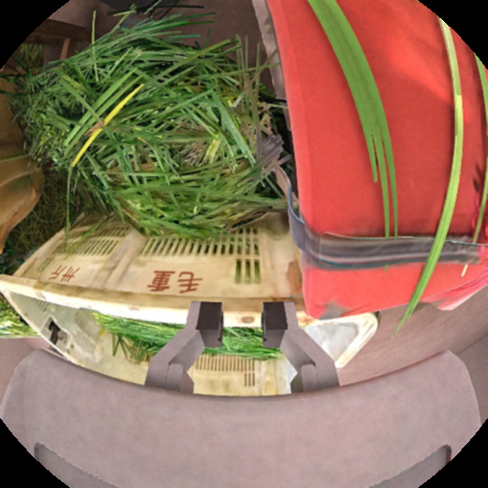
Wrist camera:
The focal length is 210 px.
| jaw tips to the long green leaf at (355,63) forward along the gripper's axis | 15 mm |
| jaw tips to the green leaf at (115,95) forward along the gripper's axis | 142 mm |
| jaw tips to the spot at (147,222) forward along the gripper's axis | 174 mm |
| jaw tips to the spot at (189,50) forward along the gripper's axis | 162 mm |
| jaw tips to the spot at (102,67) forward along the gripper's axis | 157 mm |
| the green leaf at (115,95) L/R of the fingertips | left |
| end effector lateral offset to the long green leaf at (355,63) | 42 mm to the right |
